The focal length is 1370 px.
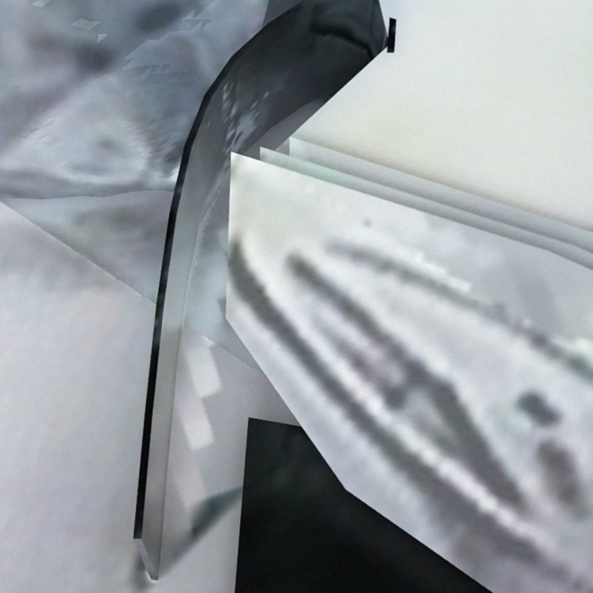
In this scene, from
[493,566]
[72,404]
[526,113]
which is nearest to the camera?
[493,566]

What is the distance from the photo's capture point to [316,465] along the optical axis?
355 mm

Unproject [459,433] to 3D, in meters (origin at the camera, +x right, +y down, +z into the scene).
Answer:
(0.040, 0.033, 0.333)

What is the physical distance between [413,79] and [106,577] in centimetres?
16.0

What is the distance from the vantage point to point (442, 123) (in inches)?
14.54

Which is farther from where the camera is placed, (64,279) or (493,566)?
(64,279)

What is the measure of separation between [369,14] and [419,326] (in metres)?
0.105

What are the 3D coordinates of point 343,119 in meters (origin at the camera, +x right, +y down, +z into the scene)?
(0.013, -0.048, 0.371)

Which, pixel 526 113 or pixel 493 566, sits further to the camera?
pixel 526 113

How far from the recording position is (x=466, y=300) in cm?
34.0

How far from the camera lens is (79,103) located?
0.402 metres

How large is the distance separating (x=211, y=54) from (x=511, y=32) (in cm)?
8.5

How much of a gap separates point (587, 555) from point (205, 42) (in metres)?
0.175

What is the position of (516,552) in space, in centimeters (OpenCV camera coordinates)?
(5.2, 6.1, 32.7)

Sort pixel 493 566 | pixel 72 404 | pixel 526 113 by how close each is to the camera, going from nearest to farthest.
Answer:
pixel 493 566 → pixel 526 113 → pixel 72 404

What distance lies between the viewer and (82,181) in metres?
0.414

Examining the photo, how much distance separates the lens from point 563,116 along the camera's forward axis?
368 mm

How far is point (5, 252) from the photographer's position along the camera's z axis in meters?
0.410

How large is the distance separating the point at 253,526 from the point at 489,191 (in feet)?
0.355

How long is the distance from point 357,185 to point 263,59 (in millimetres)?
54

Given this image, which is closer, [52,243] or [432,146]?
[432,146]

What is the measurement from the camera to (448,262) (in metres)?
0.342

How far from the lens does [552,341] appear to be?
0.336 meters
